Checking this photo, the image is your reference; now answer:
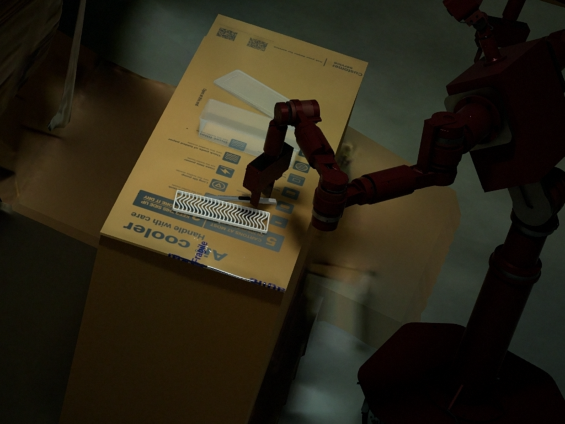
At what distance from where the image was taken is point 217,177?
4.633m

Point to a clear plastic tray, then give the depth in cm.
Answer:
(217,123), 472.2 cm

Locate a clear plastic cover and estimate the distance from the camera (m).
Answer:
(248, 91), 5.014 m

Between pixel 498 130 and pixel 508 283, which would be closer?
pixel 498 130

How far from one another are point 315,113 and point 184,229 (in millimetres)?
441

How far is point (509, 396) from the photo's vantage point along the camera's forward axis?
5105 mm

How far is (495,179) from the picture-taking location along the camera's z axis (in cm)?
456.1

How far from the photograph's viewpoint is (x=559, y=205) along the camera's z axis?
182.99 inches

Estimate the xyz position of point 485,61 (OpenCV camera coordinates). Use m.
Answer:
(0.527, -0.392, 4.606)

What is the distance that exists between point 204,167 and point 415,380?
0.928m

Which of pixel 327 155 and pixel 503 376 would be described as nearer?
pixel 327 155

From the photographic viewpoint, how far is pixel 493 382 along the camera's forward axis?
5001 millimetres

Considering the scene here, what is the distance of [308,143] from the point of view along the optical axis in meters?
4.203

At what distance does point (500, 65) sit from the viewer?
4518 millimetres

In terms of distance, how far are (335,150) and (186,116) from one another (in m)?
0.420

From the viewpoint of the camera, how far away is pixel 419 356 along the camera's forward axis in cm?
515.6

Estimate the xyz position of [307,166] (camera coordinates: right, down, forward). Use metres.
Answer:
(0.066, -0.123, 4.779)

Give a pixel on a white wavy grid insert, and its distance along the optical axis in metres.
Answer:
(187, 193), 4.524 metres

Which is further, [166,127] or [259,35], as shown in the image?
[259,35]

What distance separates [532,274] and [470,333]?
0.894ft
